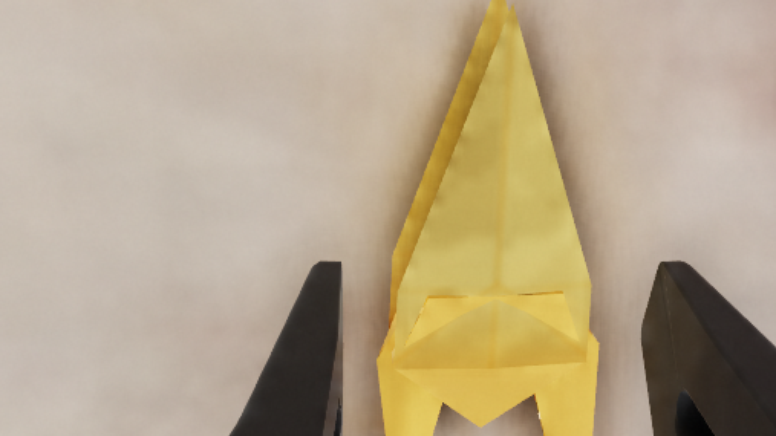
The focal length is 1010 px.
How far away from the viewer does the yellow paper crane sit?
5.0 inches.

